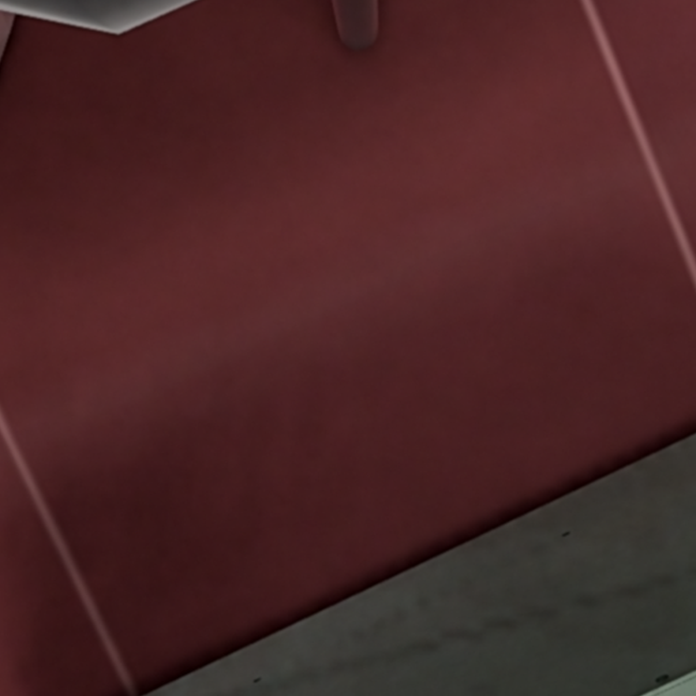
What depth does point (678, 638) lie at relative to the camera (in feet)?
1.209

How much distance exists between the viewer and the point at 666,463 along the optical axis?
1.872ft

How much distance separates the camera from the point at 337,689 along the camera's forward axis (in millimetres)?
478

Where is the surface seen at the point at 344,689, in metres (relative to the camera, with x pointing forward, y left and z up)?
(0.474, 0.001, -0.144)

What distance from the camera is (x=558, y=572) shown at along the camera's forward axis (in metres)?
0.488

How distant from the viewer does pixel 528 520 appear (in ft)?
1.934

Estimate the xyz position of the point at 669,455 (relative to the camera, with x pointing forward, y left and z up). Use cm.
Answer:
(58.3, -16.7, -5.6)

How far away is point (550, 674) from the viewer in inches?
15.32

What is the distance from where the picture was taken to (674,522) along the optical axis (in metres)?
0.480

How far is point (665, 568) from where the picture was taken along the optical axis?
1.423 feet

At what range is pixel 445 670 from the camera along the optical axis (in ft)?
1.444
